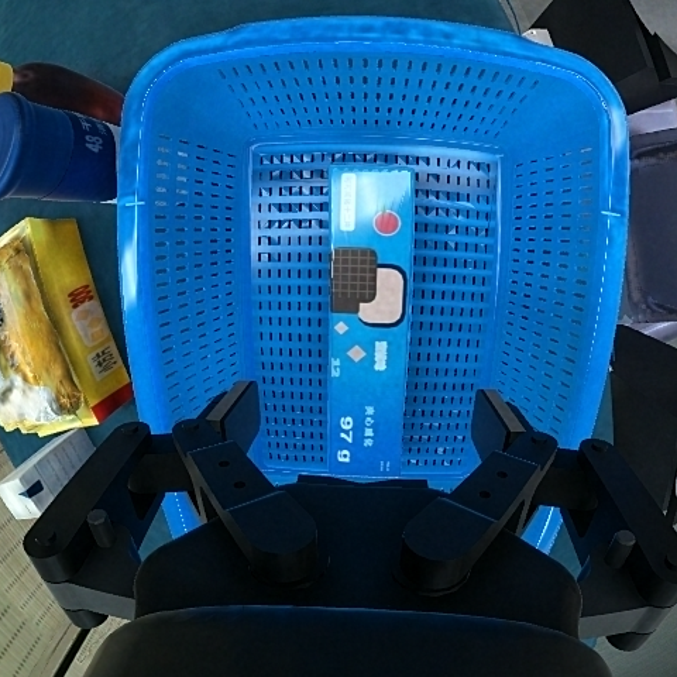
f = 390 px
finger alignment to the blue basket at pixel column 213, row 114	4 inches left, then 6 inches up.
end effector to the blue cookie box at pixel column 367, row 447 axial	4 inches.
fingertip-to-spot at pixel column 38, row 378 distance	9 inches.
sideways move to the spot at pixel column 171, row 210	4 inches left.
the spot at pixel column 129, row 281 side-to-side offset from the fingertips	5 inches left.
end effector to the blue basket axial	3 inches.
